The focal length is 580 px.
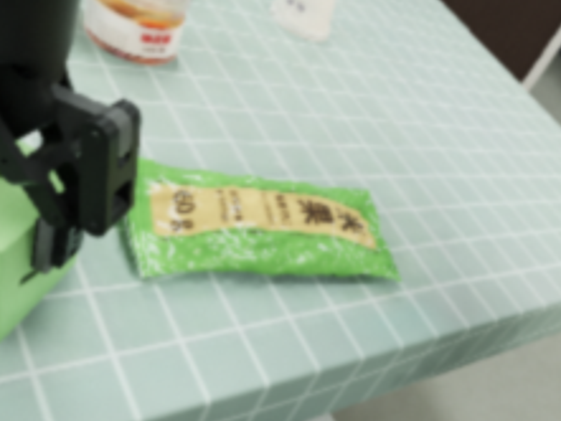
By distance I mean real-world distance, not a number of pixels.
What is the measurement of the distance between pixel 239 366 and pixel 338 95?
15.46 inches

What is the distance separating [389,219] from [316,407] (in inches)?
7.50

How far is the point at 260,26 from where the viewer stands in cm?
72.2

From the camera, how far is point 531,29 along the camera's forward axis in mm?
1300

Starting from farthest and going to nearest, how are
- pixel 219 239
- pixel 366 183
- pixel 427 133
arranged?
pixel 427 133 > pixel 366 183 > pixel 219 239

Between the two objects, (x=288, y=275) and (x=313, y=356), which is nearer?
(x=313, y=356)

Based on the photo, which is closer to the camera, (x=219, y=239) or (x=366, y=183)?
(x=219, y=239)

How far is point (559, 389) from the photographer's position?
1.495 m

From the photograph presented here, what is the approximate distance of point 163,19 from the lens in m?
0.543

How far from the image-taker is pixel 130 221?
1.337 ft

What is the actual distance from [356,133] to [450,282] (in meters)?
0.206

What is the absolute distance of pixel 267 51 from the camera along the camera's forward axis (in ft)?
2.243

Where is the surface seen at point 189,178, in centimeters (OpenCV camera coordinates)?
(-6.2, -2.1, 45.2)

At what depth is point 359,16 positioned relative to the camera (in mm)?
871

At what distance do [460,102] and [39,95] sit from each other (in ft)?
2.109

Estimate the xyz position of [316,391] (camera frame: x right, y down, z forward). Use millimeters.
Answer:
(25, 129, 405)

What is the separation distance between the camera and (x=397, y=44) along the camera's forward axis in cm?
85.3
